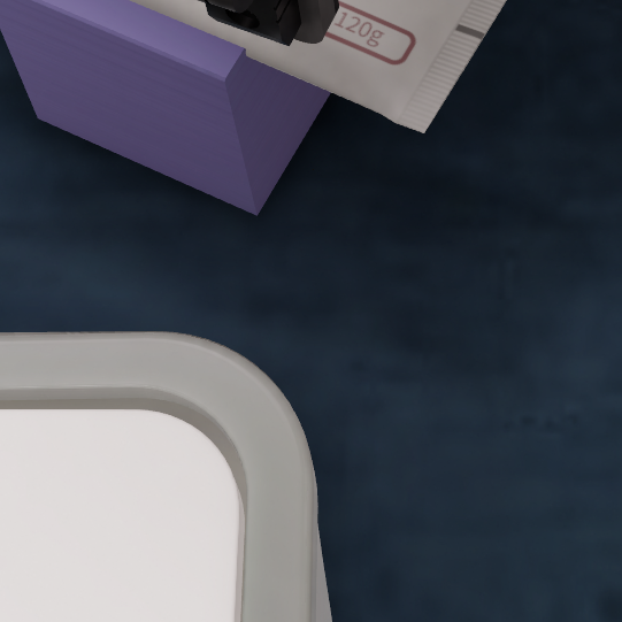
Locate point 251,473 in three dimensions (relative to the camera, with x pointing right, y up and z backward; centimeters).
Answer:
(-1.0, -2.6, -31.1)

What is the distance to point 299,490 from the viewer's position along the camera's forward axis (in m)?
0.31

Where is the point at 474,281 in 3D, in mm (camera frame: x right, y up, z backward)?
(43, 8, -507)

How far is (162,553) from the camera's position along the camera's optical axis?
308 mm

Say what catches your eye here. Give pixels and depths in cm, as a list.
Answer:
- purple holder (105, 48): 47.4 cm

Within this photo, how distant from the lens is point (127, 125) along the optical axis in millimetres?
510

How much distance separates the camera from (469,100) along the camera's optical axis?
1.736ft

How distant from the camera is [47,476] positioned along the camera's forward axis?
12.41 inches

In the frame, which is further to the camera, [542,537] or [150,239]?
[150,239]

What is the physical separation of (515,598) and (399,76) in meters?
0.13

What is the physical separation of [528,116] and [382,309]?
7.0 centimetres

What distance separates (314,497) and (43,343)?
0.05 metres

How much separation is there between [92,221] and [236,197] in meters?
0.04

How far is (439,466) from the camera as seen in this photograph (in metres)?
0.49

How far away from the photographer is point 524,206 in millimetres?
514

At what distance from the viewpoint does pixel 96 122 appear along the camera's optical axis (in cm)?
51.9

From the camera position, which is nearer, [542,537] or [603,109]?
[542,537]
